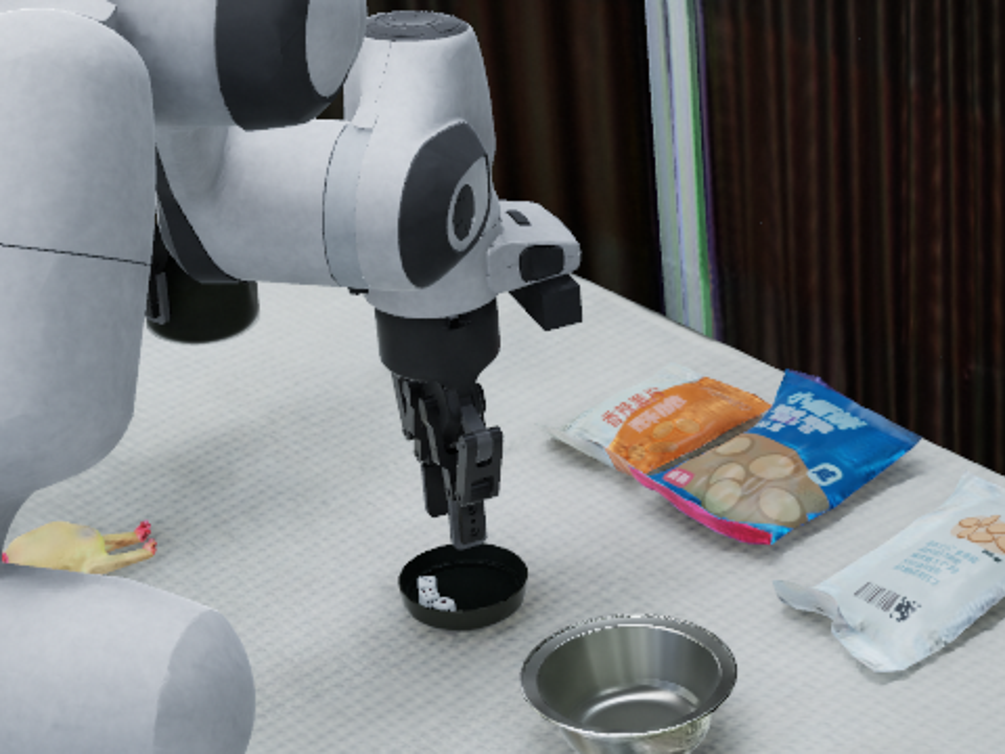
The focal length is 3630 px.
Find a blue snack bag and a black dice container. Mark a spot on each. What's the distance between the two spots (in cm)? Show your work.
Blue snack bag: at (779, 457), depth ≈ 238.3 cm
Black dice container: at (476, 591), depth ≈ 231.2 cm
Offset across the image ≈ 21.3 cm
Depth offset = 238.3 − 231.2 = 7.1 cm
Distance = √(offset across the image² + depth offset²) = √(21.3² + 7.1²) = 22.5 cm
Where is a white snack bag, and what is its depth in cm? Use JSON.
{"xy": [897, 583], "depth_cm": 227.1}
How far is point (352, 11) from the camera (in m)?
1.680
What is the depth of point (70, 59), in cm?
158.5
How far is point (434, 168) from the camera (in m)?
2.043
